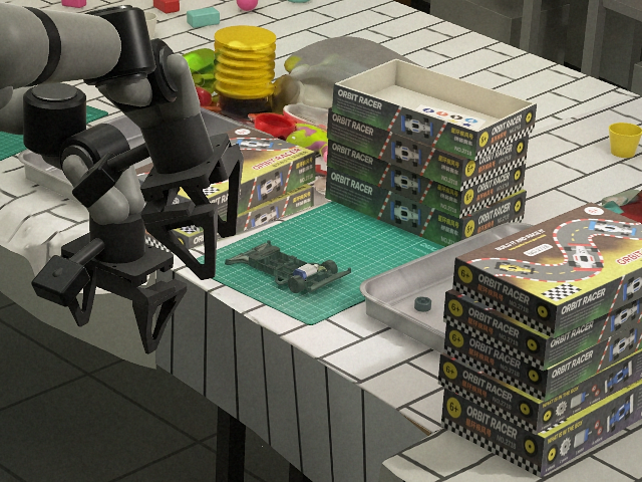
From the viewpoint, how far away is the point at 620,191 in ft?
9.367

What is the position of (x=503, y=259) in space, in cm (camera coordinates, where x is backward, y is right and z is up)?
(-218.7, 19.6, -2.0)

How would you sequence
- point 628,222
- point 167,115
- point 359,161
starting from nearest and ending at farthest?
point 167,115 → point 628,222 → point 359,161

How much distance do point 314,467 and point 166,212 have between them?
67.1 centimetres

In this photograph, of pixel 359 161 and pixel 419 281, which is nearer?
pixel 419 281

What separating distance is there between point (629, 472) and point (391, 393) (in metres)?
0.293

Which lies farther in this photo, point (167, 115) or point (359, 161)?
point (359, 161)

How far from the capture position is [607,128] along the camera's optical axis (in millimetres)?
3062

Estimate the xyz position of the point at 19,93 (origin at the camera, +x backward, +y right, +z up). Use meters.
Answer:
(-2.065, -0.307, 0.150)

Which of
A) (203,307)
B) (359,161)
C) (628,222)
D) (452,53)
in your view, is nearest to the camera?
(628,222)

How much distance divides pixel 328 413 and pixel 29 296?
22.85 inches

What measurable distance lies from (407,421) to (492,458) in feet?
0.391

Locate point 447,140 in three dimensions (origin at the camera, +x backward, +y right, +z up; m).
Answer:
(-2.603, 0.163, 0.129)

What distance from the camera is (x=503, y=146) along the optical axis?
8.643ft

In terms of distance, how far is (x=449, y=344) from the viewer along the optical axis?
221.9cm

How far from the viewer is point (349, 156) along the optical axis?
107.31 inches

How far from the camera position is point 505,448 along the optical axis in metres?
2.196

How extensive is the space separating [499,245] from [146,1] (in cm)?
153.1

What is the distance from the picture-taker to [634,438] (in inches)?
88.78

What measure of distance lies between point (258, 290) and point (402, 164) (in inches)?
11.07

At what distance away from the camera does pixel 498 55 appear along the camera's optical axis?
3.349 meters

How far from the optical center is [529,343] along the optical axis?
2.129 metres
